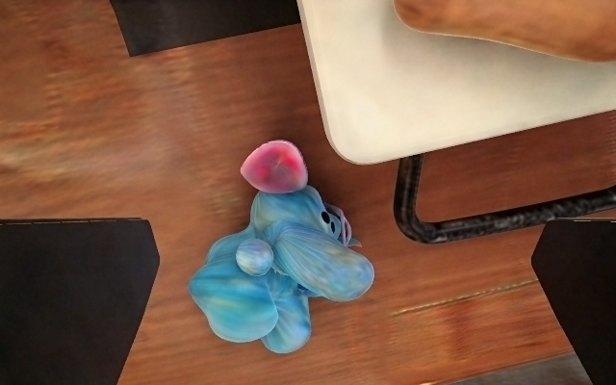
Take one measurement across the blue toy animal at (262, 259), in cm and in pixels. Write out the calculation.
Actual size ≈ 6.9 cm
Edges: (198, 305), (336, 207)
Apparent size = √((336 − 198)² + (305 − 207)²) = 169 px
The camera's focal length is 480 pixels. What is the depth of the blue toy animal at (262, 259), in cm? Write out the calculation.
Distance from the camera = focal length × actual size / apparent size = 480 × 6.9 / 169 = 19.6 cm
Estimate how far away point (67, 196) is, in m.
0.209
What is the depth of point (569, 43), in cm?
8.8
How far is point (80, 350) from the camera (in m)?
0.065
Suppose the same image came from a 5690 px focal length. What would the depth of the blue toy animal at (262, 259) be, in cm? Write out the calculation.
Distance from the camera = focal length × actual size / apparent size = 5690 × 6.9 / 169 = 232.3 cm
